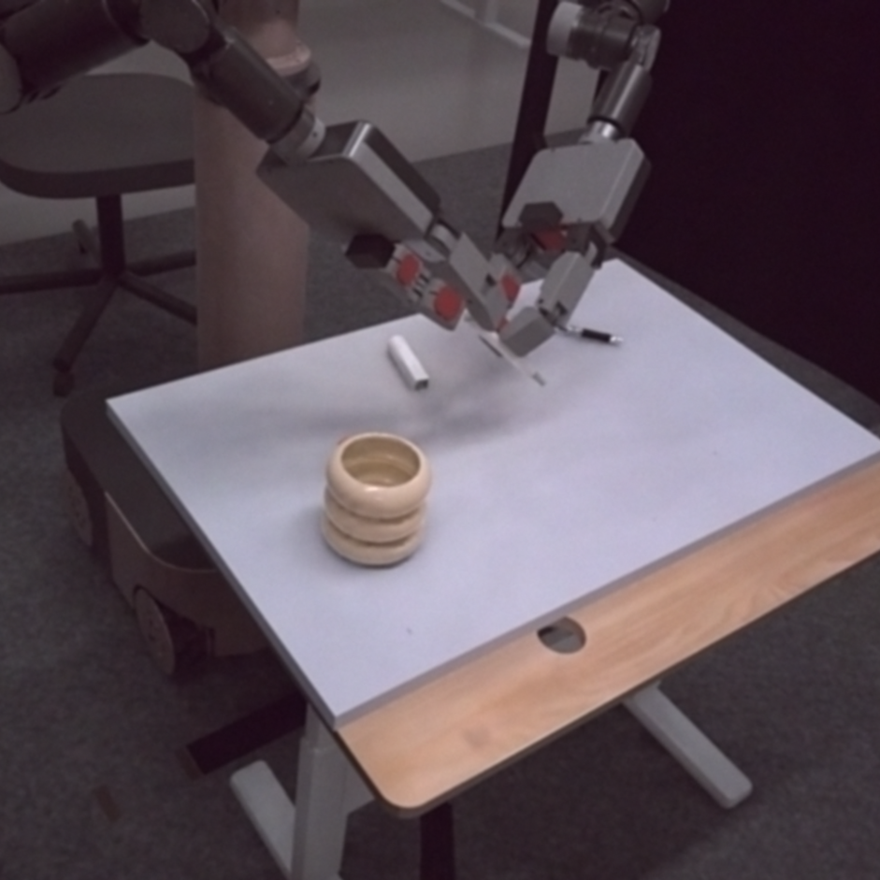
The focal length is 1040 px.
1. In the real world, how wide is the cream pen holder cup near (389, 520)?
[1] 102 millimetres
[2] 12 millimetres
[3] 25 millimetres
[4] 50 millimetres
1
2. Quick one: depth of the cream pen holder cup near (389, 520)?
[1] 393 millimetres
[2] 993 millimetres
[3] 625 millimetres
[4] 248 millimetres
2
